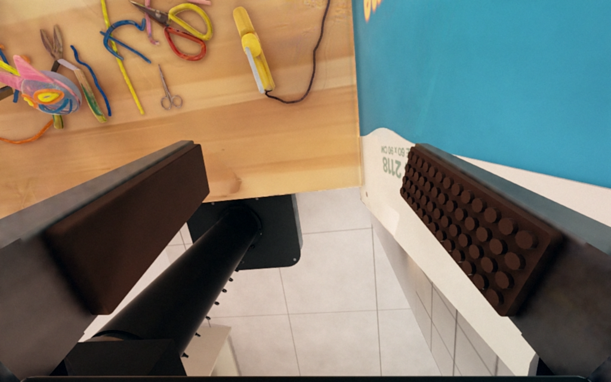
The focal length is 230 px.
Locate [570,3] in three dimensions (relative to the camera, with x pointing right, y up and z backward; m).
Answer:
(0.135, 0.095, -0.116)

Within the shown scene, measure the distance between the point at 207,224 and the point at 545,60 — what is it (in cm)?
106.6

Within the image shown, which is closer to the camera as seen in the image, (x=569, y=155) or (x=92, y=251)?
(x=92, y=251)

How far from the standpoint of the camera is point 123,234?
47 mm

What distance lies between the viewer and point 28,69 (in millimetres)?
409

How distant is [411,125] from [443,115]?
62 millimetres

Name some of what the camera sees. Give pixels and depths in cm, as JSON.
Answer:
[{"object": "large scissors", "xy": [161, 19], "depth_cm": 44.6}, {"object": "yellow hot glue gun", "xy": [246, 34], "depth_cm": 37.4}]

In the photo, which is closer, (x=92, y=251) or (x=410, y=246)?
(x=92, y=251)

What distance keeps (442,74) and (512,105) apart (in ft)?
0.272

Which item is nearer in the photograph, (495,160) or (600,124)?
(600,124)

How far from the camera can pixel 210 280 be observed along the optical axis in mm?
593

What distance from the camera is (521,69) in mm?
144

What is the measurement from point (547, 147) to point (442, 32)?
0.462 ft

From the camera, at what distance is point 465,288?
0.225 m

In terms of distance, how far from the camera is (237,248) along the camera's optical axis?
0.763 m

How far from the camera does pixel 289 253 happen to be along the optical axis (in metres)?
1.010

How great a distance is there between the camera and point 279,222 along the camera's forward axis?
97.1cm

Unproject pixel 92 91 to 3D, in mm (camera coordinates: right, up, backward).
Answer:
(-468, 218, -502)
